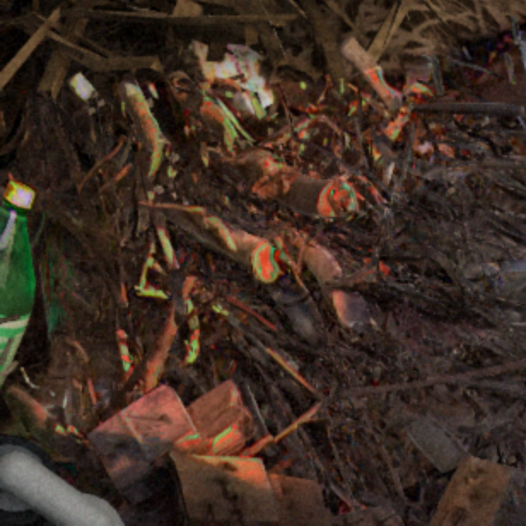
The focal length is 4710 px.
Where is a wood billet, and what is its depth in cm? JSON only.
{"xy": [139, 446], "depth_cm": 428.3}
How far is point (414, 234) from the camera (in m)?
4.529
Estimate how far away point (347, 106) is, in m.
4.585
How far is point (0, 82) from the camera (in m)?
4.666
